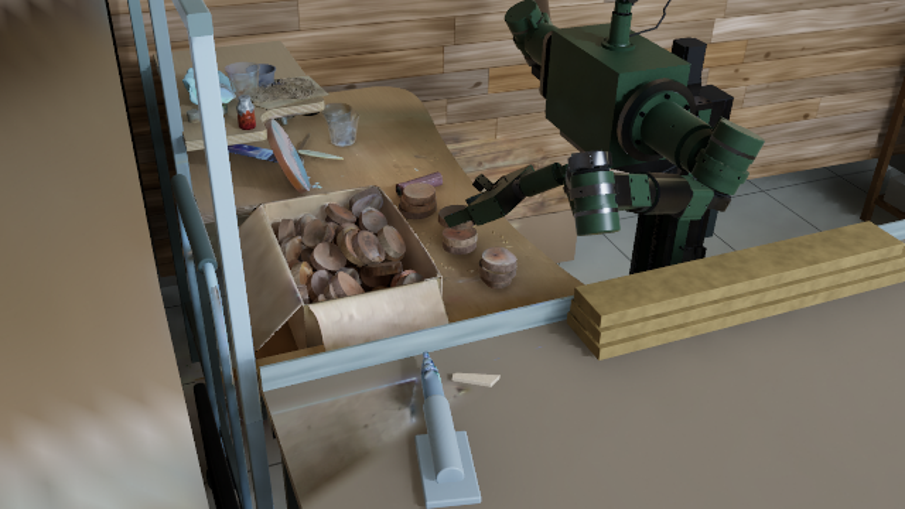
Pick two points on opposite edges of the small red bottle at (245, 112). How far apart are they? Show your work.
Real size ≈ 7.4 cm
Edge pixels: (243, 94), (247, 129)
Size in pixels = √((247 − 243)² + (129 − 94)²) = 35 px
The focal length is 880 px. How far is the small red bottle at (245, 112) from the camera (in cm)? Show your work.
Depth = focal length × real size ÷ size in pixels = 880 × 7.4 ÷ 35 = 186.1 cm
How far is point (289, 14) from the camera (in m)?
2.406
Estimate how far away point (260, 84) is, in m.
2.046
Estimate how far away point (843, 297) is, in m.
1.490
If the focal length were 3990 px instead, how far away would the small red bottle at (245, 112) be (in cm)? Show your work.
Depth = focal length × real size ÷ size in pixels = 3990 × 7.4 ÷ 35 = 843.6 cm
